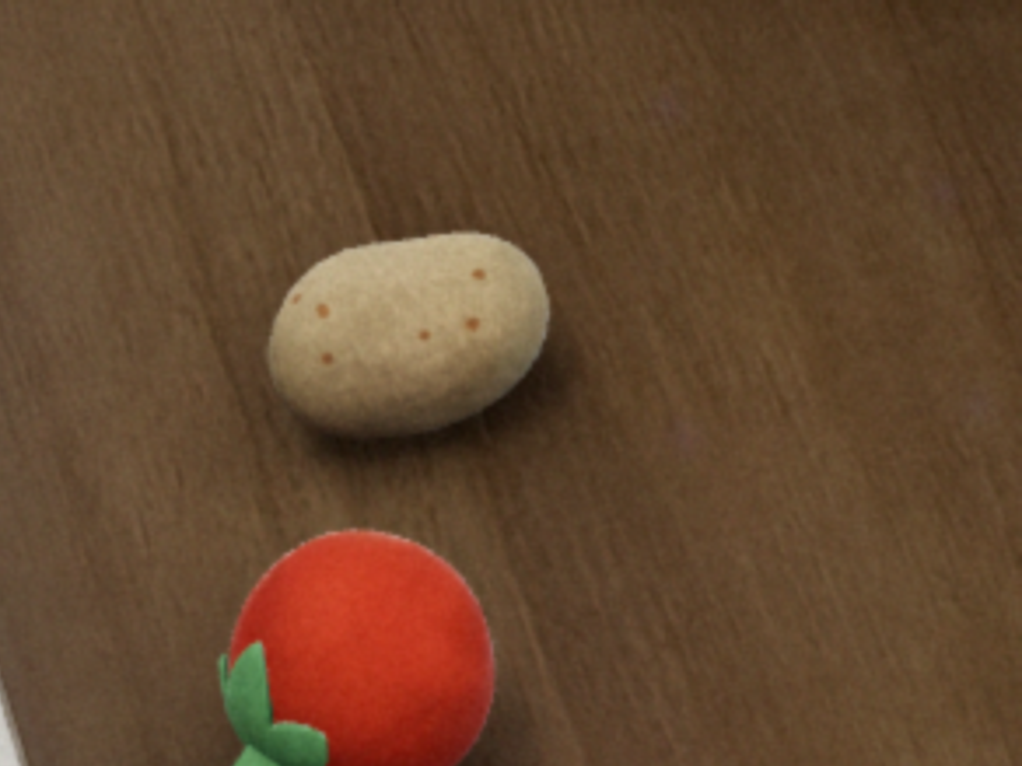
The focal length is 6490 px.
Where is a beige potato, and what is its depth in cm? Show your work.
Position in the image: (365, 362)
Edges: (270, 359), (549, 315)
Span in the image = √((549 - 270)² + (359 - 315)²) = 282 px
Physical span ≈ 5.9 cm
Distance from the camera = focal length · physical span / span in the image = 6490 · 5.9 / 282 = 135.8 cm
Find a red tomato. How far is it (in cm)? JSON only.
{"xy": [379, 697], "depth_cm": 123.9}
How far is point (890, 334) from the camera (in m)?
1.365
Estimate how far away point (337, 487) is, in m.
1.347
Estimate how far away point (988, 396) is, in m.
1.346
